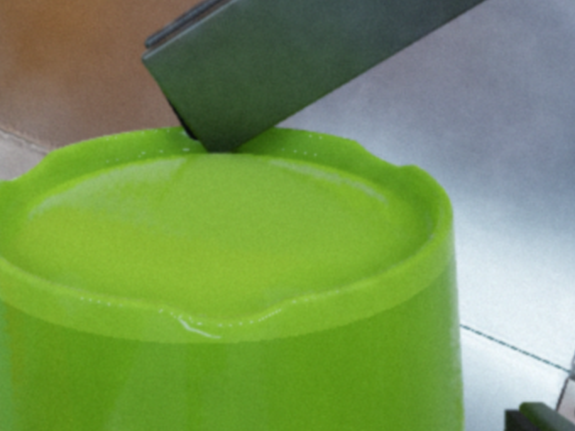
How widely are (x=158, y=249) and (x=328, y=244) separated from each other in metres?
0.03

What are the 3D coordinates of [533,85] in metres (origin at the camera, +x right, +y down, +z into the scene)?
(0.100, -0.053, 0.425)

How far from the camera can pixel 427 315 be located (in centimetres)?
18.0

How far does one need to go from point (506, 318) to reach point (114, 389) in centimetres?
25.0

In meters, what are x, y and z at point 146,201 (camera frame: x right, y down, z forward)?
(-0.028, -0.003, 0.201)

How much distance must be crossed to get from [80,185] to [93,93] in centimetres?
21.4

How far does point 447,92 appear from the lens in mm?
423

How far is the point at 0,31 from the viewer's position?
0.43m

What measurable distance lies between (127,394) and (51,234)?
0.04 m

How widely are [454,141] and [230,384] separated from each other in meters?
0.27

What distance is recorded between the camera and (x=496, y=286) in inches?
15.47

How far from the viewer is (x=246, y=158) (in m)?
0.23

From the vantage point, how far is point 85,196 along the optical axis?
0.20 m

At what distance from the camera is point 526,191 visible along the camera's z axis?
40.8 cm

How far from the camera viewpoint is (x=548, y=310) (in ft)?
1.28

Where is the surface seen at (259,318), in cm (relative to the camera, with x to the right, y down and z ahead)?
(-0.4, 1.6, 16.0)

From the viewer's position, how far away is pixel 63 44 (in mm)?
427
